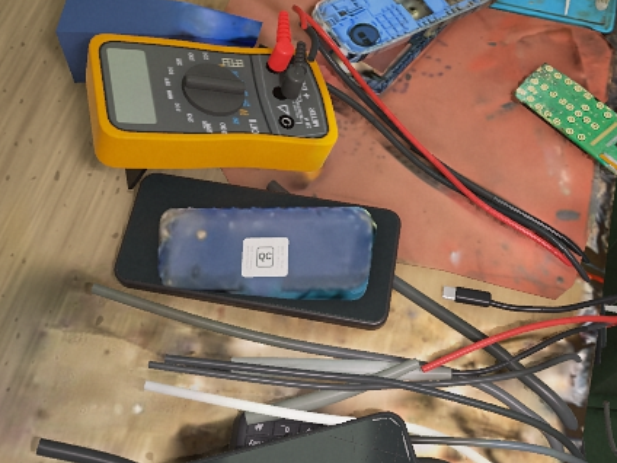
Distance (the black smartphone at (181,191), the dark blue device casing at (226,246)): 0.05 m
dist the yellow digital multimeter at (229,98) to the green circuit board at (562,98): 0.22 m
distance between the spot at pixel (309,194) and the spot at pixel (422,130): 0.09 m
